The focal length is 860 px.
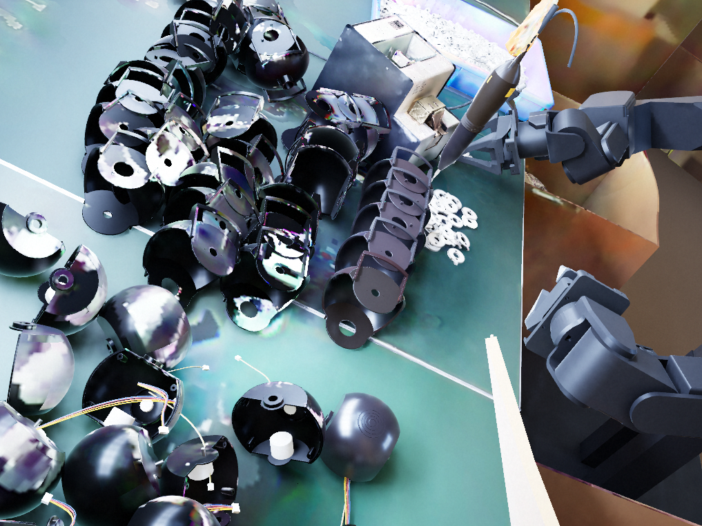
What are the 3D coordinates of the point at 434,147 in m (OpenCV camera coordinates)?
(0.127, -0.176, 1.302)

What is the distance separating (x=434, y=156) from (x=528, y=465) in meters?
0.925

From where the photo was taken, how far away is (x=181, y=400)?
75.8cm

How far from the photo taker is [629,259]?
6.133 feet

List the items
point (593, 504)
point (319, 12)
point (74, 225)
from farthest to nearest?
1. point (319, 12)
2. point (593, 504)
3. point (74, 225)

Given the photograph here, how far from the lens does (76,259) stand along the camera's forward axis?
785 mm

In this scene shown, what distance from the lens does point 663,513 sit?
4.093 ft

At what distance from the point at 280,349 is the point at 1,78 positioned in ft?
1.558

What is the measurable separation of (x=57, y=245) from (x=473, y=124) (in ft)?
1.921

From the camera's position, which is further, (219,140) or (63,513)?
(219,140)

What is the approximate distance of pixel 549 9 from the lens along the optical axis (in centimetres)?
106.2

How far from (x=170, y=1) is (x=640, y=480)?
1231 millimetres

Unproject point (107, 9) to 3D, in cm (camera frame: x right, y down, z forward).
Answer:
(-34.8, -36.3, 122.5)

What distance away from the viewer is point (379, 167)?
3.862 feet

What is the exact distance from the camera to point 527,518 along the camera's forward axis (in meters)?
0.496

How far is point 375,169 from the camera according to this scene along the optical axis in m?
1.174

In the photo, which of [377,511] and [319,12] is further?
[319,12]
